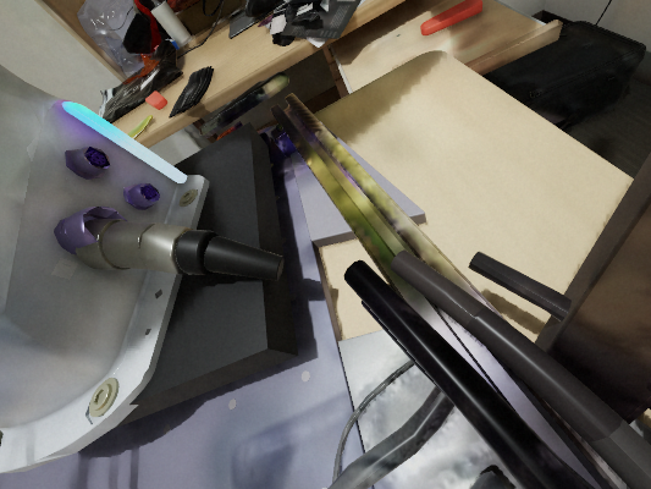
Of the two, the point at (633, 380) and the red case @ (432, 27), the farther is the red case @ (432, 27).
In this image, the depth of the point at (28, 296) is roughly 122 millimetres.
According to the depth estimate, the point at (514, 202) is 152 millimetres from the camera.
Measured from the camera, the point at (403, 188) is 197 millimetres away.
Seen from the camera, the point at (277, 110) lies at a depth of 257 millimetres.
